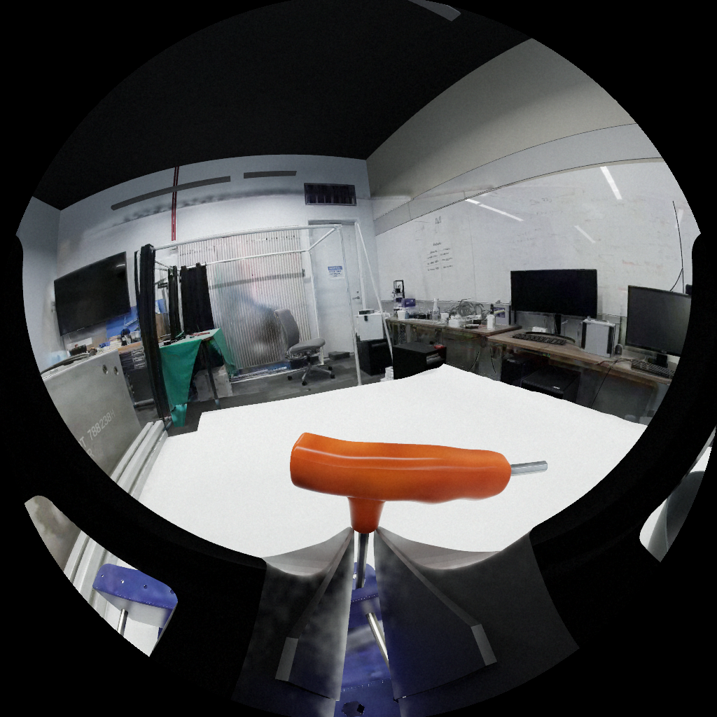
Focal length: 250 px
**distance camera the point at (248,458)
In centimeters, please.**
33.1 cm

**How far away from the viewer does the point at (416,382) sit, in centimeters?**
56.6 cm

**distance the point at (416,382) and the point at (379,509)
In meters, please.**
0.505 m

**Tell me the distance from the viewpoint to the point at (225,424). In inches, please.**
17.2 in

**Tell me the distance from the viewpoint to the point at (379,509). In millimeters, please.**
76 mm

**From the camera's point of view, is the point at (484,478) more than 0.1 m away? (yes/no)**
no

